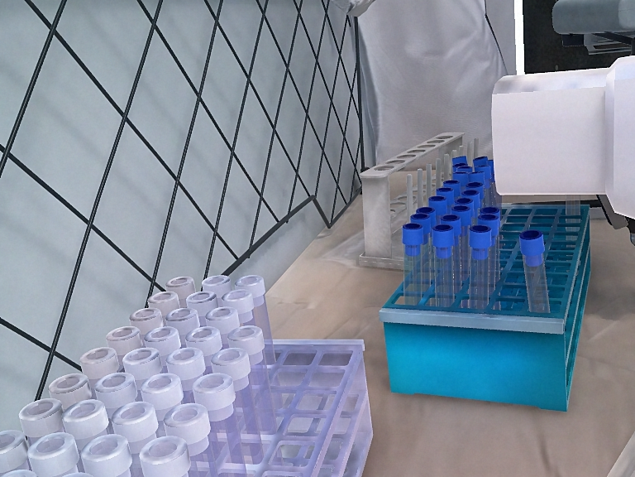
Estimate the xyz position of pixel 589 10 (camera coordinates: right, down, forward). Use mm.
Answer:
(160, -134, 409)

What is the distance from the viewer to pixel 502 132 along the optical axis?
82 mm

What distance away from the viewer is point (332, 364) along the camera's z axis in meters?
0.414

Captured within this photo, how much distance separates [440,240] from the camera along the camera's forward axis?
42.9 centimetres

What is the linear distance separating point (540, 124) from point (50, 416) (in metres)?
0.245

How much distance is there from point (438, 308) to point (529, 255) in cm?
7.0

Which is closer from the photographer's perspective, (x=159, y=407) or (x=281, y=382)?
(x=159, y=407)

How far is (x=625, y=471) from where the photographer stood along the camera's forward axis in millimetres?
95

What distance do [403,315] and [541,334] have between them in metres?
0.084

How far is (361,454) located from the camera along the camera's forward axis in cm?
40.2

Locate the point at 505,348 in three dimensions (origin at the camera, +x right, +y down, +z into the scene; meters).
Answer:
(0.116, 0.067, 0.427)

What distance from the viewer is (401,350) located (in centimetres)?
45.7

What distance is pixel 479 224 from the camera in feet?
1.450

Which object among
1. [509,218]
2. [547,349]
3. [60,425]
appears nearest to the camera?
[60,425]

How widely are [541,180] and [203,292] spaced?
31.2cm

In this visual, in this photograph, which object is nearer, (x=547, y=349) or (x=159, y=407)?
(x=159, y=407)

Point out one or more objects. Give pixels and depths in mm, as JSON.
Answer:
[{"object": "white test tube rack", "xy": [378, 203], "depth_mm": 686}]

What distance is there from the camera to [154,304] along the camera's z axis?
14.73 inches
